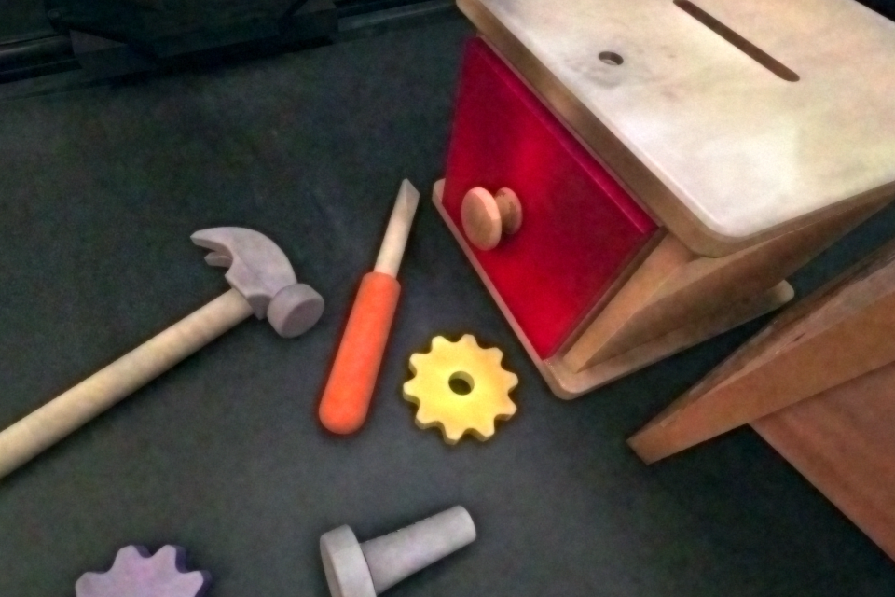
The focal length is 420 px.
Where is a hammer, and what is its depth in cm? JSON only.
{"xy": [262, 278], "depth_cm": 19.9}
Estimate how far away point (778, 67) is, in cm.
14.4
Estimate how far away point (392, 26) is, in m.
0.363
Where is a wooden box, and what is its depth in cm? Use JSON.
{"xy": [684, 124], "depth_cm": 12.3}
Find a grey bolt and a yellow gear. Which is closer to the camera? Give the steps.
Grey bolt: pixel (375, 568), depth: about 14.2 cm
Yellow gear: pixel (450, 417), depth: about 18.5 cm
Depths: 14.2 < 18.5
Closer: grey bolt
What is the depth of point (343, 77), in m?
0.321
